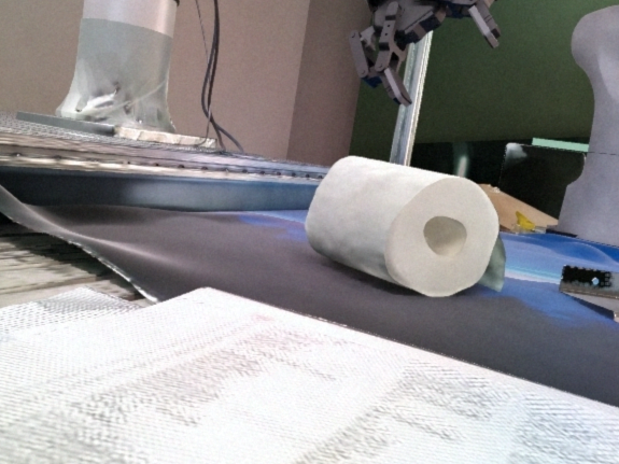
- Give me the depth of the white toilet paper seen at [388, 228].
- 418 mm.
- what is distance of pixel [75, 392] to the camera
- 198 mm.
- Find the depth of pixel [146, 388].
- 210 mm.
- Which is closer to the camera if you compare pixel [375, 284] and pixel [308, 305]?
- Pixel [308, 305].
- What's the straight distance from pixel [146, 388] over to the white toilet paper seen at [388, 228]?
- 243 mm.
- I want to know how far pixel [169, 238] is from pixel [47, 427].
- 348 mm.
- Less than 360 mm from the camera: is that where pixel [169, 238] is?
- Nope.
- depth of pixel [196, 324]
- 281 mm.
